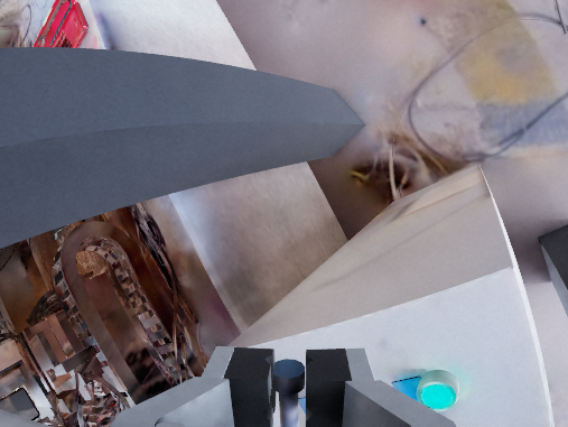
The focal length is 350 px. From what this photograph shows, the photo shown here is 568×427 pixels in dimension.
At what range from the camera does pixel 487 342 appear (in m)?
0.18

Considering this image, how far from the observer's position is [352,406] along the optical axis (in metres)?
0.06

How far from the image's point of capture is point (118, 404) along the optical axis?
0.49m

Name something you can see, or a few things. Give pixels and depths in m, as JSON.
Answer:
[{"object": "teal button", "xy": [433, 396], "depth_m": 0.194}, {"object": "red tool case", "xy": [73, 26], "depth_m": 0.595}, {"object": "screw", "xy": [282, 383], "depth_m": 0.076}]

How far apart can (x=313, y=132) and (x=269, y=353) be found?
0.66 m

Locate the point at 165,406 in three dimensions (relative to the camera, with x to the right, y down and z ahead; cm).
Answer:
(-2.2, 3.4, 5.5)

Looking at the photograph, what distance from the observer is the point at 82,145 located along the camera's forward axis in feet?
0.90

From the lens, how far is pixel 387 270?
30.1 centimetres

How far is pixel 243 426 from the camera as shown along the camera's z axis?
68 millimetres

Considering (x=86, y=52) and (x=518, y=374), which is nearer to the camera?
(x=518, y=374)

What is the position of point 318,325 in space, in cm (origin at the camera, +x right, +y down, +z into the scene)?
(2.5, 8.2, 24.9)

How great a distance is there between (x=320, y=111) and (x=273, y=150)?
164 millimetres

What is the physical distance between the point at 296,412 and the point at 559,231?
95.2 cm

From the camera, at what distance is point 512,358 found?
0.17 m

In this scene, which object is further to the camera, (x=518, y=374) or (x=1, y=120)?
(x=1, y=120)

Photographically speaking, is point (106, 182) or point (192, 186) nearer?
point (106, 182)

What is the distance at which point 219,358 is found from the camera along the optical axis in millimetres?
75

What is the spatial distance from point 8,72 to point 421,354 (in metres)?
0.41
